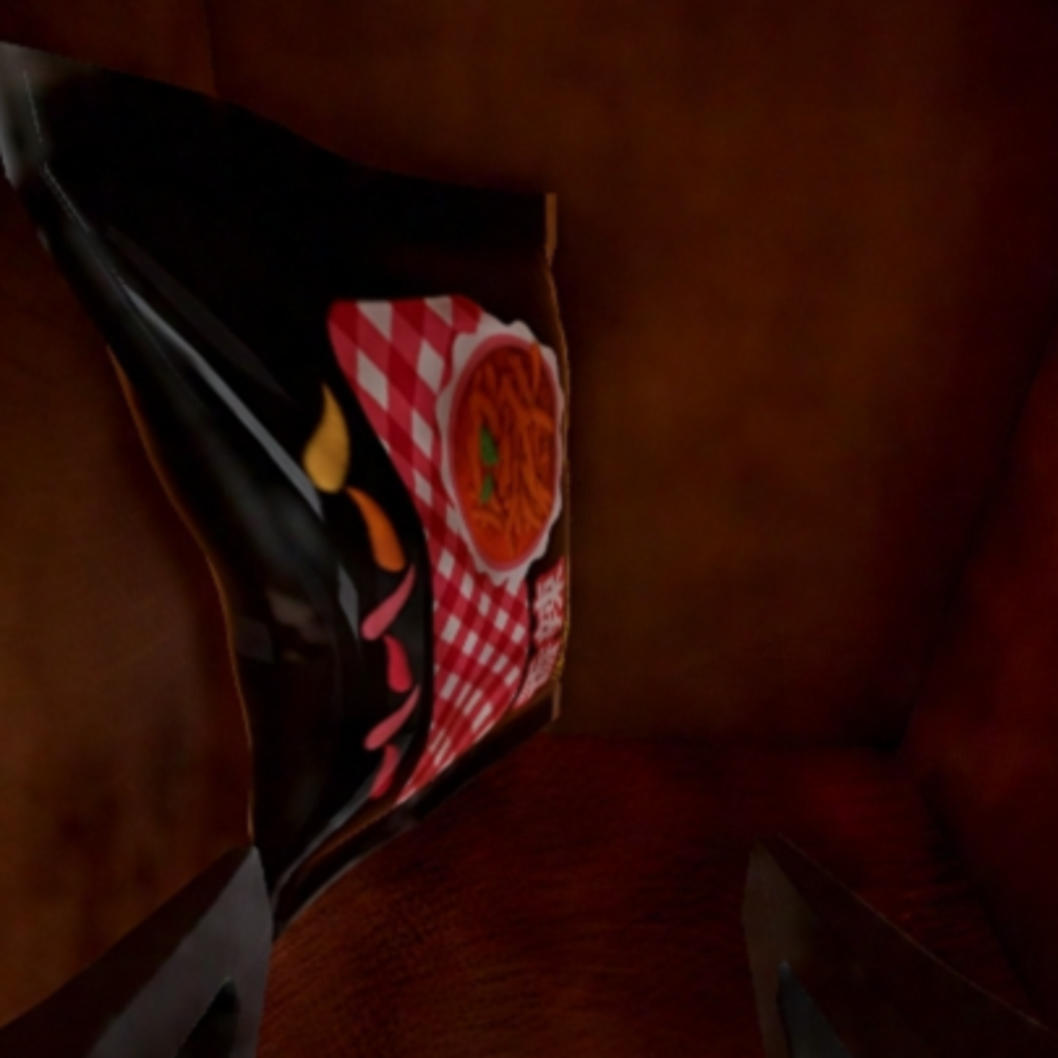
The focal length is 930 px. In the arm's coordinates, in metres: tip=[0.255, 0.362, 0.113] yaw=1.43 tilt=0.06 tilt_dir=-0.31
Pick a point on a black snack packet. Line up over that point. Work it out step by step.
Black snack packet: pixel (327, 309)
Going straight down, the gripper lands at: (510, 469)
Offset right in the picture ≈ -0.032 m
Offset up in the picture ≈ 0.043 m
Picture right, in the arm's axes = (cos(yaw), sin(yaw)) = (cos(1.43), sin(1.43)) = (0.140, 0.990)
Picture up, in the arm's axes = (-sin(yaw), cos(yaw)) = (-0.990, 0.140)
Move = offset right · picture right + offset up · picture up = -0.032 · (0.140, 0.990) + 0.043 · (-0.990, 0.140) = (-0.047, -0.026) m
Goal = tip + move = (0.255, 0.362) + (-0.047, -0.026) = (0.208, 0.336) m
Distance to move = √((-0.047)² + (-0.026)²) = 0.054 m
Lined up before the move (within 0.02 m)? 0.054 ≥ 0.02, so no
